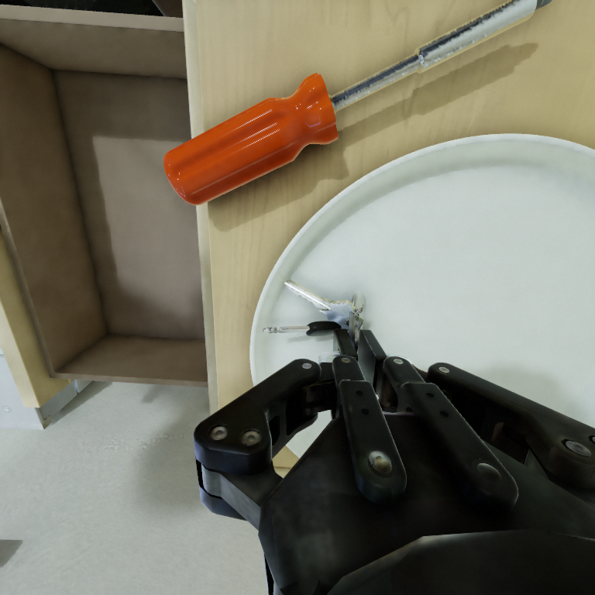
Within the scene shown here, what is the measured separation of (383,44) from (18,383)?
440 millimetres

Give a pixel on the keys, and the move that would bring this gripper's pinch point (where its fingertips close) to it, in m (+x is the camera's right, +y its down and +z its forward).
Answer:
[349,317], offset (-0.004, -0.017, -0.014)

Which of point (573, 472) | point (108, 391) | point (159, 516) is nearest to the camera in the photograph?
point (573, 472)

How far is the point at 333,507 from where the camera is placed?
0.203ft

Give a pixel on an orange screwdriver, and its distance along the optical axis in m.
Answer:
(246, 149), 0.124 m

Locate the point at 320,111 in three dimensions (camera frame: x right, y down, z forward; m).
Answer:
(0.010, -0.082, 0.118)

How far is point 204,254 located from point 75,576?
13.22 inches

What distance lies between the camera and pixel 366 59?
135 millimetres

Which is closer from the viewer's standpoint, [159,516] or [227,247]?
[227,247]

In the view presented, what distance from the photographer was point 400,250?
0.535 feet

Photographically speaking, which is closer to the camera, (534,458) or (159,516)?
(534,458)

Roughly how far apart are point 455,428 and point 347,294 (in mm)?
105

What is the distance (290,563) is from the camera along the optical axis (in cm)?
5.2

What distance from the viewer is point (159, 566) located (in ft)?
0.875

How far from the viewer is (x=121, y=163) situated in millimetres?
313

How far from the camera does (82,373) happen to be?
0.311 metres

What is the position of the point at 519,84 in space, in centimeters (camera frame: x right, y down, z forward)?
(11.4, -10.9, 13.7)

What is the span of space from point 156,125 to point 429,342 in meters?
0.353

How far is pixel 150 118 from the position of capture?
0.297 m
